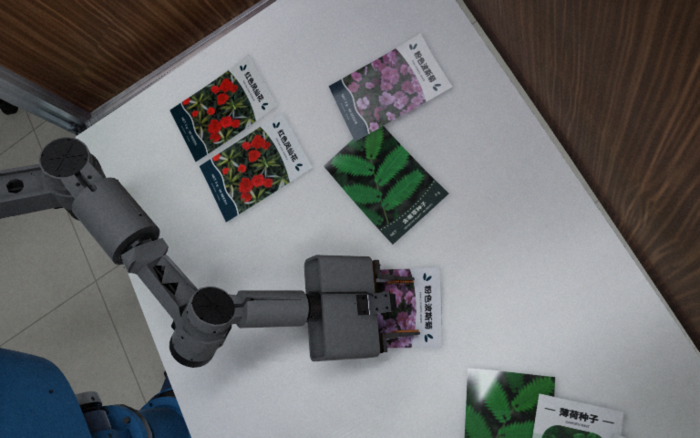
### Can the hand, opened 200 mm, get around the green leaf seed packet located at 392,181?
yes

### Can you tell how far the pink flower seed packet located at 397,85 is from the camera?
About 1039 mm from the camera.

### depth of the red flower seed packet located at 273,151
1082 mm.

